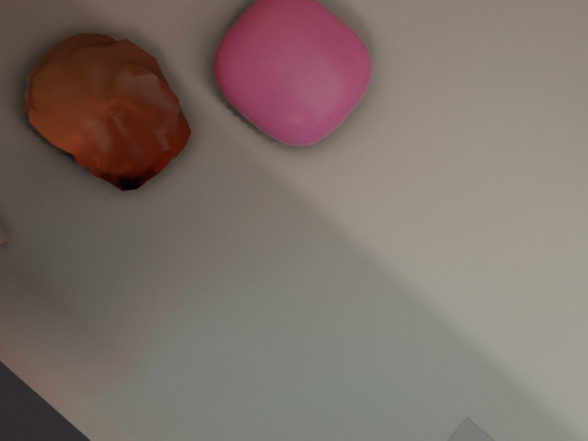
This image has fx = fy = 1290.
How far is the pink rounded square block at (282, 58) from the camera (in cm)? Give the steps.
Real size ≈ 7.8 cm
Opposite edges: (238, 19), (346, 116)
Size in the image = √((346 − 238)² + (116 − 19)²) = 145 px
Distance = focal length × real size / size in the image = 1290 × 7.8 / 145 = 69.4 cm
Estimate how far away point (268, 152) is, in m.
0.718
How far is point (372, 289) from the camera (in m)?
0.713
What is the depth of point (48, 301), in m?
0.701
